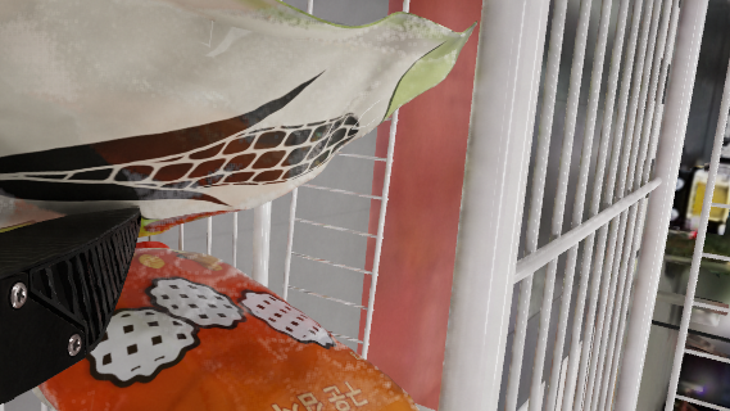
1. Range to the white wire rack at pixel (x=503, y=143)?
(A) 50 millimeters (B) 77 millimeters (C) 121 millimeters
(C)
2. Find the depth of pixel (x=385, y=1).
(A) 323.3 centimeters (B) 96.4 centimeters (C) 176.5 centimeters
(C)
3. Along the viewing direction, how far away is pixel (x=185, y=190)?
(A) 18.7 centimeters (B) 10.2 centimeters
(A)
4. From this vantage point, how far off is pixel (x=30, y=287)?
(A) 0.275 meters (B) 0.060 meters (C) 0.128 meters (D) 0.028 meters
(C)
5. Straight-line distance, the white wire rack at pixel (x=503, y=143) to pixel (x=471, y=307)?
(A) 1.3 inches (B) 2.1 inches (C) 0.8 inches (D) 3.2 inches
(A)
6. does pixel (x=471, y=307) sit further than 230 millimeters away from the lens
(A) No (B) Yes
(A)
